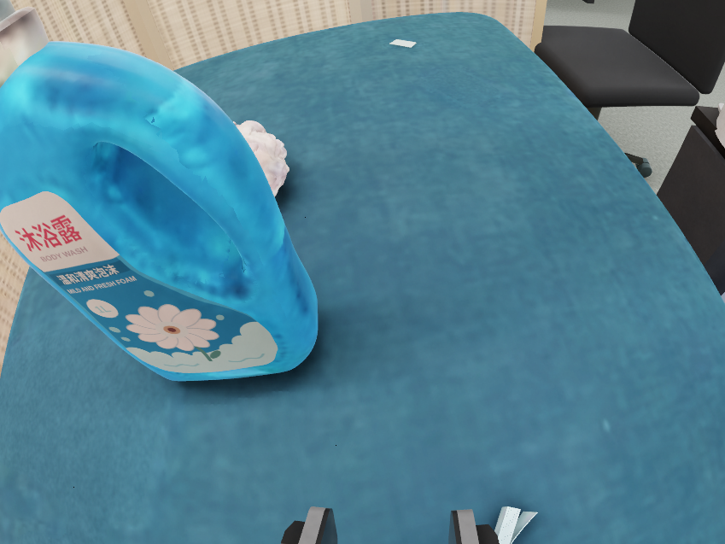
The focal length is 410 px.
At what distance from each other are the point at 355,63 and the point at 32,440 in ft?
1.900

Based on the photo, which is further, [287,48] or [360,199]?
[287,48]

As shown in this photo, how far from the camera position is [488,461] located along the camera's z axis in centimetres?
22.0

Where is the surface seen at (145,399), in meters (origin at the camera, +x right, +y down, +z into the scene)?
(-0.172, 0.097, 0.277)

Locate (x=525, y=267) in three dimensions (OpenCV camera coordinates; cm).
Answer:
(12.5, -0.4, 29.3)

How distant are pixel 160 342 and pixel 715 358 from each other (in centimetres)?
38.5

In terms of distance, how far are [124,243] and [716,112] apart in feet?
2.054

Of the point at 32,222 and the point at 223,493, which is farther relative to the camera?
the point at 223,493

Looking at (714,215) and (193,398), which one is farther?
(714,215)

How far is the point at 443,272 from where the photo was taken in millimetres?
301

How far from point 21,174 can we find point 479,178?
0.340m

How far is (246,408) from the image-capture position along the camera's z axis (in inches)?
10.37

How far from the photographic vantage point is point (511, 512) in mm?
184

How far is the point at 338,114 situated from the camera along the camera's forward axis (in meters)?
0.439

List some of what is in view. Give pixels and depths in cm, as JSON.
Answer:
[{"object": "blue pump bottle", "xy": [99, 226], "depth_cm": 14.1}]

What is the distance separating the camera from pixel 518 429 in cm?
22.8

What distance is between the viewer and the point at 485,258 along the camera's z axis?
0.303m

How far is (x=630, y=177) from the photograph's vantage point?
13.06 inches
